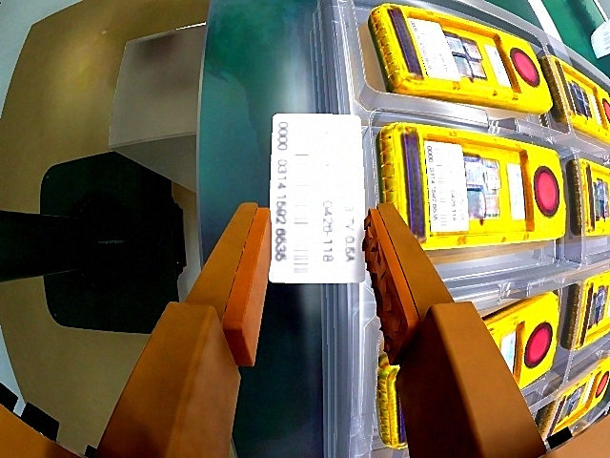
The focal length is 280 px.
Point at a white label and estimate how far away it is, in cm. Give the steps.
Position in the image: (331, 178)
Edges: (316, 113), (316, 283)
Span in the image = 283 − 113 = 170 px
Physical span ≈ 4.5 cm
Depth = focal length × physical span / span in the image = 280 × 4.5 / 170 = 7.4 cm
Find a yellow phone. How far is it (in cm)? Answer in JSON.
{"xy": [506, 76], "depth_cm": 13.4}
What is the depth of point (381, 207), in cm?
6.4
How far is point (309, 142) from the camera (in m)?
0.071
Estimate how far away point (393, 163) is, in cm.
11.9
